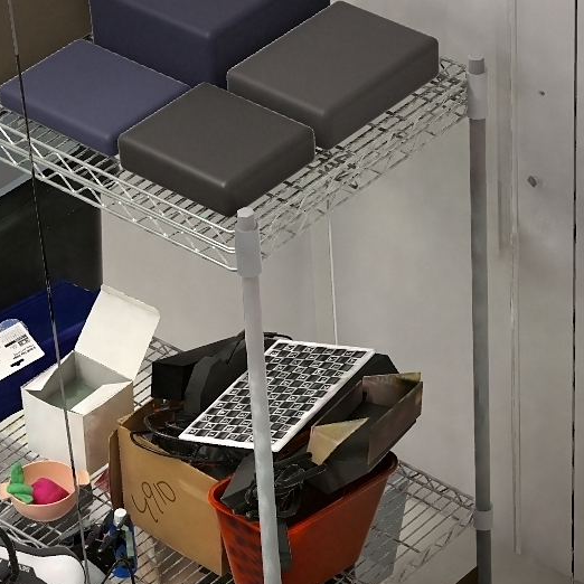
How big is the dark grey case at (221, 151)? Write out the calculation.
Real span: about 22.7 cm
Opposite edges: (146, 118), (285, 180)
Span in the image = sqrt((285 - 146)^2 + (180 - 118)^2) = 152 px
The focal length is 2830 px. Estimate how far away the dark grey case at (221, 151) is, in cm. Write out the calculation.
Depth = focal length * real span / span in the image = 2830 * 22.7 / 152 = 422.6 cm
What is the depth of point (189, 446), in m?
4.643
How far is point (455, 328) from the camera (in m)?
5.488
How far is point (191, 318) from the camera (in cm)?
605.2
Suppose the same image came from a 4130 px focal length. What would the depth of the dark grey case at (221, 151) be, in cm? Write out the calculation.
Depth = focal length * real span / span in the image = 4130 * 22.7 / 152 = 616.8 cm
